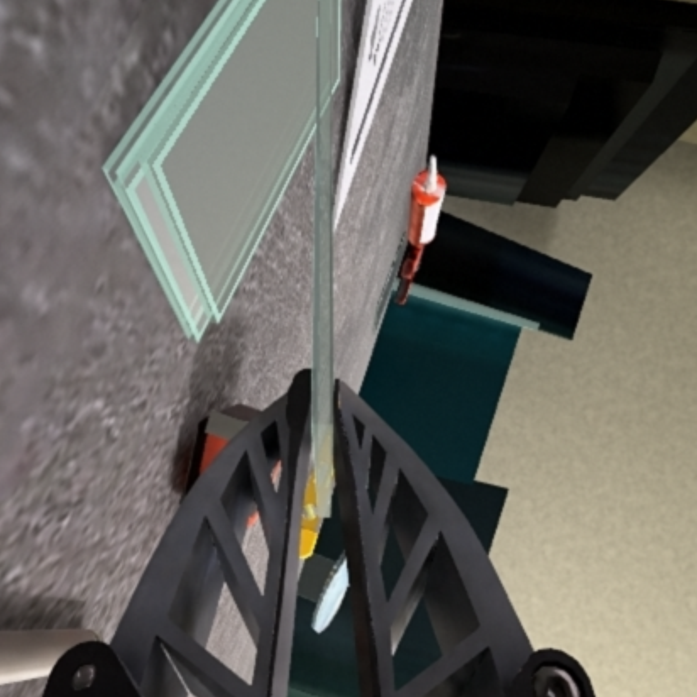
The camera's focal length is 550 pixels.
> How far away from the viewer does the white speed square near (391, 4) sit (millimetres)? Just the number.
341
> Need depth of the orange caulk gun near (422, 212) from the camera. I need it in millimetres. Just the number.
947
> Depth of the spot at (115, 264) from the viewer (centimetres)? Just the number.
15.6
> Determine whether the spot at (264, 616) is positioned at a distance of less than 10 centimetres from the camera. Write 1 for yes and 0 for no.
1
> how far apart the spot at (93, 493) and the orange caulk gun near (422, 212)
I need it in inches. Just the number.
33.1
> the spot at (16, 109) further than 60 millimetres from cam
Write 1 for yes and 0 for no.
1
